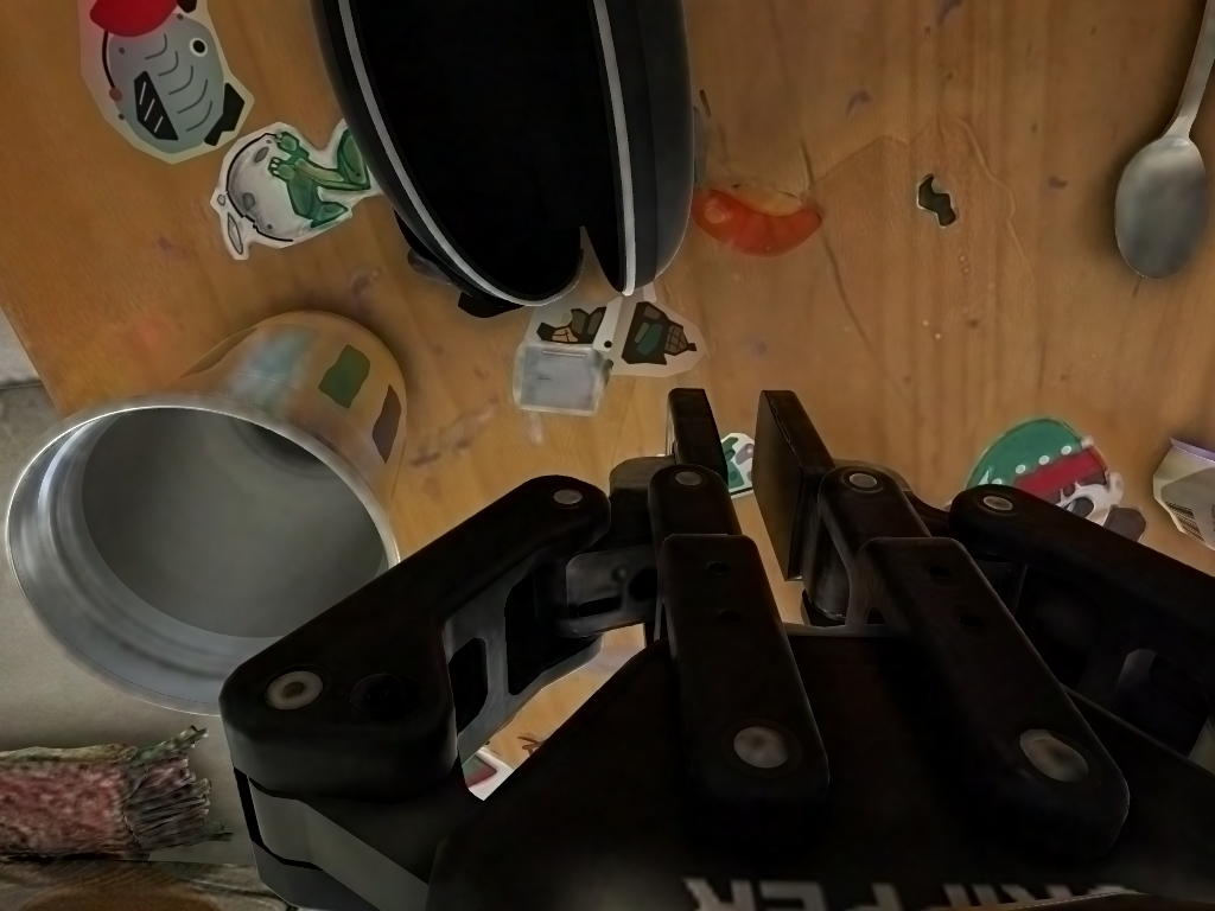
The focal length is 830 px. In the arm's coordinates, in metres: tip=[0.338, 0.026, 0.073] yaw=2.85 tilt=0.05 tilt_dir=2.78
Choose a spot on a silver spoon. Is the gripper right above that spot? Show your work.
Silver spoon: pixel (1161, 236)
Spot straight below the gripper: (646, 256)
Gap right in the picture ≈ 0.190 m
Gap up in the picture ≈ 0.012 m
Picture right, in the arm's axes = (cos(yaw), sin(yaw)) = (cos(2.85), sin(2.85)) = (-0.958, 0.287)
Picture up, in the arm's axes = (-sin(yaw), cos(yaw)) = (-0.287, -0.958)
Move = gap right × picture right + gap up × picture up = 0.190 × (-0.958, 0.287) + 0.012 × (-0.287, -0.958) = (-0.185, 0.043) m
Goal = tip + move = (0.338, 0.026) + (-0.185, 0.043) = (0.153, 0.069) m
Distance to move = √((-0.185)² + 0.043²) = 0.190 m
Lined up (within 0.02 m)? 0.190 ≥ 0.02, so no
